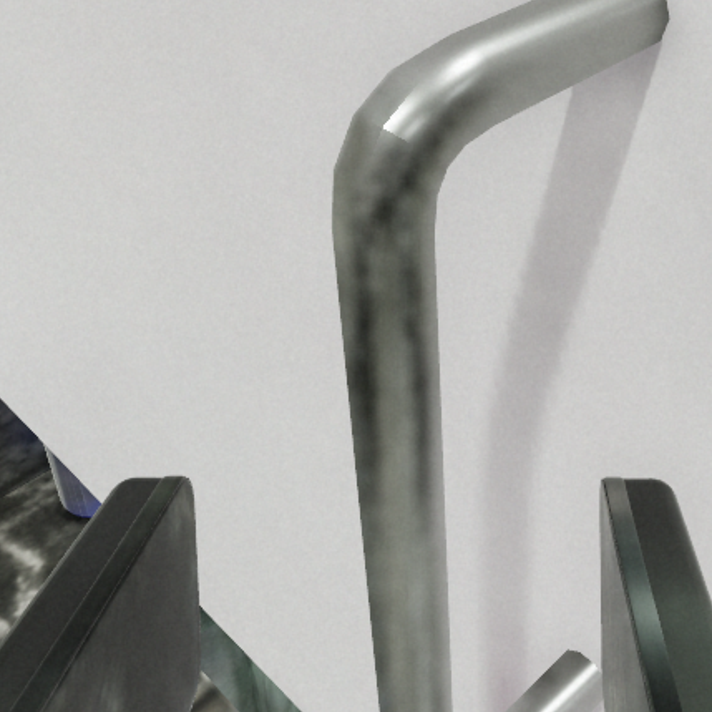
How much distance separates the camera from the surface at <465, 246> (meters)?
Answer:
0.127 meters
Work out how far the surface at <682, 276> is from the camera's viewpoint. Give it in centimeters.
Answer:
10.2 centimeters
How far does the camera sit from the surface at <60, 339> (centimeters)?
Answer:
27.2 centimeters
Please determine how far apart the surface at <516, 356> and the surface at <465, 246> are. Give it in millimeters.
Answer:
15 millimeters
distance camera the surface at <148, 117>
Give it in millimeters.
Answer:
177 millimeters
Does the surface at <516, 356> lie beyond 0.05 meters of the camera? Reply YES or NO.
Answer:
YES
